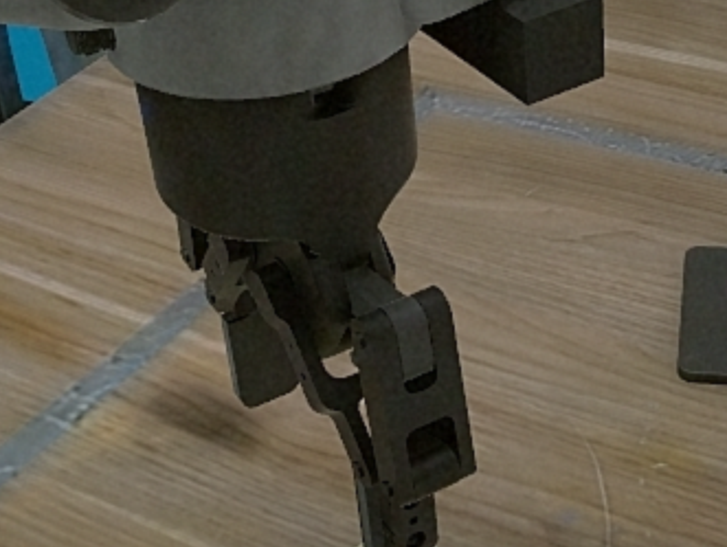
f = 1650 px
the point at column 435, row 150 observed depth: 36 in
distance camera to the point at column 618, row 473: 27 in
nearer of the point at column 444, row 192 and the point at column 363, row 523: the point at column 363, row 523
